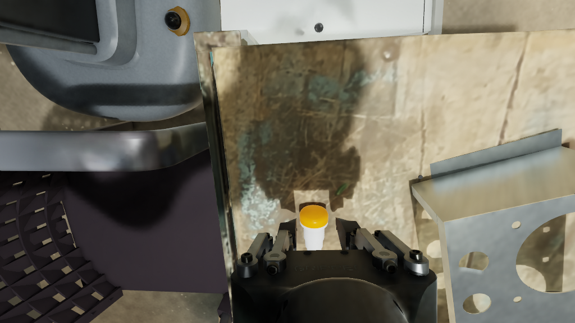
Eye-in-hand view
Query: I'd like the distance from the camera to the orange capped indicator lamp @ 315,221. [inches] Leave out the unit.
Result: 9
Query: Range to the spot at 563,261? [inches] Leave out the unit.
Result: 10
Query: Find the distance between the spot at 185,0 and the camera. [inches] Leave out the unit.
Result: 23
Query: Estimate how far the spot at 235,176 lies from the orange capped indicator lamp @ 315,221 in the physical scene. [inches] Leave out the unit.
Result: 3
Query: Taking depth into account, what's the distance between the spot at 455,173 and the spot at 563,261? [inches] Leave out the unit.
Result: 6
